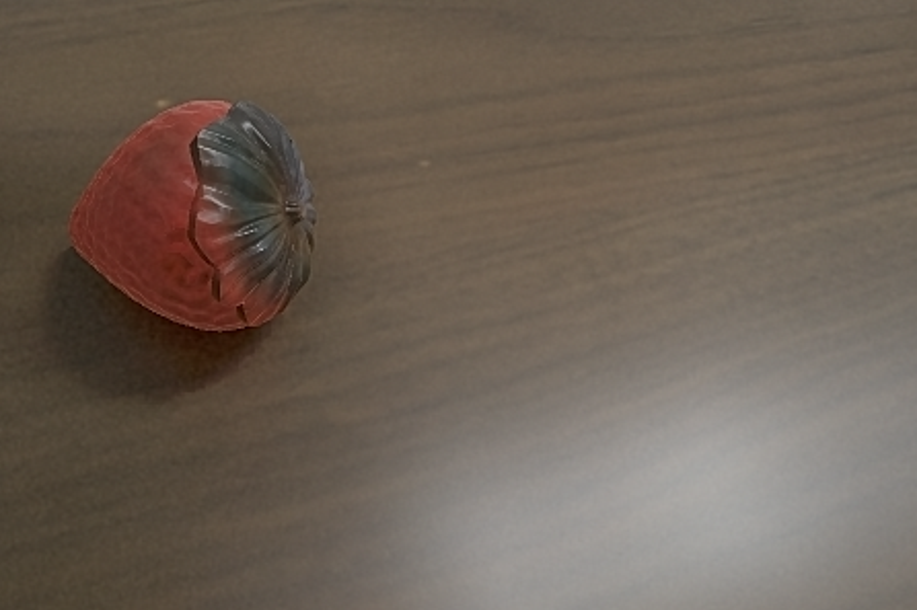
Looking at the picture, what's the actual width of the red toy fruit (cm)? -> 4.1 centimeters
